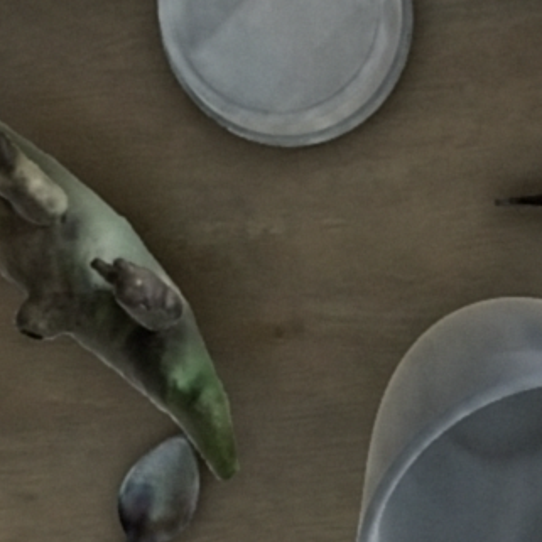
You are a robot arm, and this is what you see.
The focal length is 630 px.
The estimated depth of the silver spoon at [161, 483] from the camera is 267mm.
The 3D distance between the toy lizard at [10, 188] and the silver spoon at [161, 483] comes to 134mm.
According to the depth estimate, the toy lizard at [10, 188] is 189mm from the camera.
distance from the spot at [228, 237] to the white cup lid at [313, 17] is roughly 86mm
